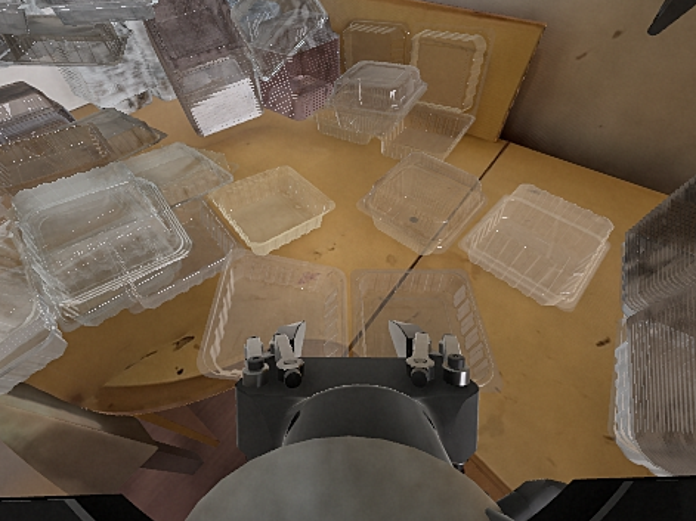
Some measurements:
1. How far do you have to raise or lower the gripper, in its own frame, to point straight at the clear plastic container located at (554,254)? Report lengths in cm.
It's 5.1 cm up in the gripper's frame.
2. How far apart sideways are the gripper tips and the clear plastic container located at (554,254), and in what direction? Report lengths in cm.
Around 17.0 cm right.
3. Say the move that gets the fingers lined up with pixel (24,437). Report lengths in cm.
35.2 cm left and 15.6 cm down, roughly.
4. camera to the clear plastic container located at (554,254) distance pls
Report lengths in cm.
Around 25.2 cm.
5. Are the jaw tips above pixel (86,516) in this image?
Yes.
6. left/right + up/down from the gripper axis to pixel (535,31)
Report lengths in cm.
You'd move 21.0 cm right and 28.8 cm up.
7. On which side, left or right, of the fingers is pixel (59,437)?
I'm going with left.
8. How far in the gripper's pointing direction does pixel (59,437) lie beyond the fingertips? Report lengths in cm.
12.7 cm ahead.
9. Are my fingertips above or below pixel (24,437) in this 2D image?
In the 2D image, the fingertips are above pixel (24,437).
